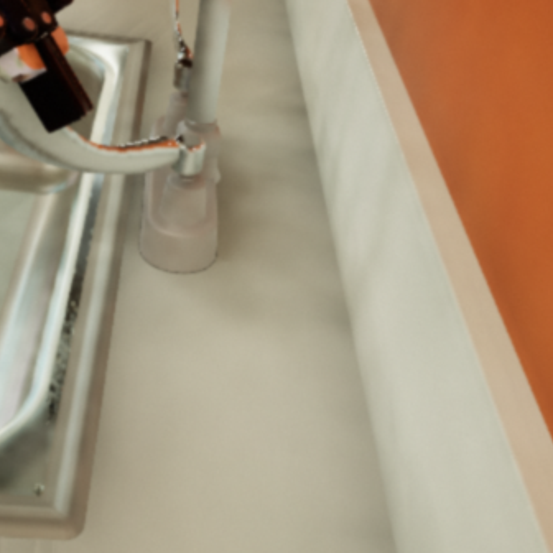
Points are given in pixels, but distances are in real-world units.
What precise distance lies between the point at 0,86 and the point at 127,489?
18.7cm

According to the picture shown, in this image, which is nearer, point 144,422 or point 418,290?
point 418,290

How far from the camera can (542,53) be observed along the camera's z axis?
29.1 centimetres

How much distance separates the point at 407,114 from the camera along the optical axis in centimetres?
42.6

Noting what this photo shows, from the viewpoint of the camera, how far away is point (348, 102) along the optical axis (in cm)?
51.1

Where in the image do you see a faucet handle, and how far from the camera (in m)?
[183,66], 0.514 m

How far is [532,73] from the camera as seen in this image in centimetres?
29.7

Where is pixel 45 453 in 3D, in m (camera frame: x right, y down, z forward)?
(-0.094, 0.072, 0.349)

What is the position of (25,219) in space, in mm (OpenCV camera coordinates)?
(-195, -44, 664)

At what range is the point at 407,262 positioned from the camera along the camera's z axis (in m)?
0.365

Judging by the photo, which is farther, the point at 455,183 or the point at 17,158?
the point at 17,158

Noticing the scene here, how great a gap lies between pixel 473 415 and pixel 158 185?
262 mm

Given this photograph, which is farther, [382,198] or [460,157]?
[382,198]

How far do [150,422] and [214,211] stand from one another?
14.3 cm

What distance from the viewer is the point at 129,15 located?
74.0cm

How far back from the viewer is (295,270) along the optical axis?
0.482m

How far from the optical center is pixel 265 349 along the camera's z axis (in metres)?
0.425

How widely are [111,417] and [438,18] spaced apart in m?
0.240
